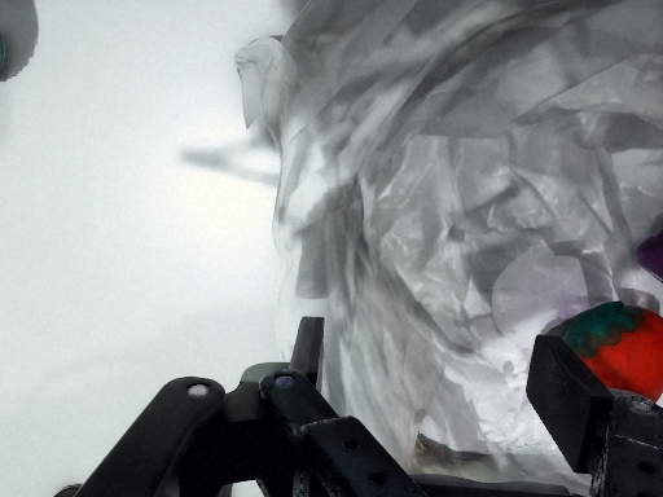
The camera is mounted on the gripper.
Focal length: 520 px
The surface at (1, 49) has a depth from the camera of 22.3 cm.
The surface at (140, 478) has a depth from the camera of 8.5 cm.
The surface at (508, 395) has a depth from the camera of 26.2 cm.
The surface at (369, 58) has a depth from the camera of 19.6 cm.
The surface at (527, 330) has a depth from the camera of 25.2 cm.
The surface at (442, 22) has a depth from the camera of 19.0 cm.
